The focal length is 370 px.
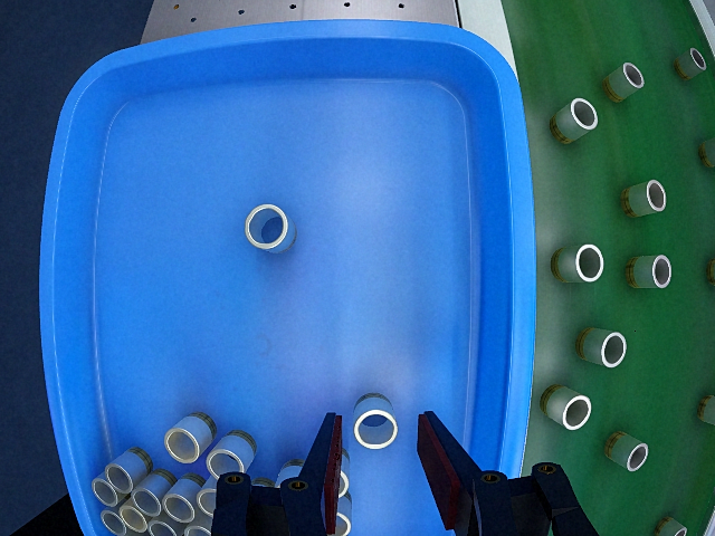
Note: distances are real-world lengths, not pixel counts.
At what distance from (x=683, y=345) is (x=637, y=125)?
0.194m

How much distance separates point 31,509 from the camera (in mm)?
888

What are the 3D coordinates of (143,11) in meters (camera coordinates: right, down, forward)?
(-0.794, -0.952, 0.963)

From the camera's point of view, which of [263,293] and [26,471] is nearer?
[263,293]

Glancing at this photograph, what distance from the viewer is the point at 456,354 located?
0.208 meters

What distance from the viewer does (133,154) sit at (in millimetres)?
212

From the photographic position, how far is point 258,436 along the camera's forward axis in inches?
8.11

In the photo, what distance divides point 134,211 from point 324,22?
16.9 cm

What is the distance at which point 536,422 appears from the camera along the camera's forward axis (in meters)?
0.217

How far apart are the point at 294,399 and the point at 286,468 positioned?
0.044m

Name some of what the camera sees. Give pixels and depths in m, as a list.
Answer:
- sleeve (361, 410): 0.183 m

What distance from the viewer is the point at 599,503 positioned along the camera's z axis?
0.216 metres

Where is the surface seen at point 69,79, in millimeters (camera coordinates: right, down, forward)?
(-1085, -710, 952)

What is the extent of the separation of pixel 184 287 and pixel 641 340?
0.331 meters

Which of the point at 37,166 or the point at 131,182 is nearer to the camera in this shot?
the point at 131,182

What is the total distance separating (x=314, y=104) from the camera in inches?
8.40

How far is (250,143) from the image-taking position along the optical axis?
0.212 metres

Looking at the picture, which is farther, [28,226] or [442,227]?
[28,226]
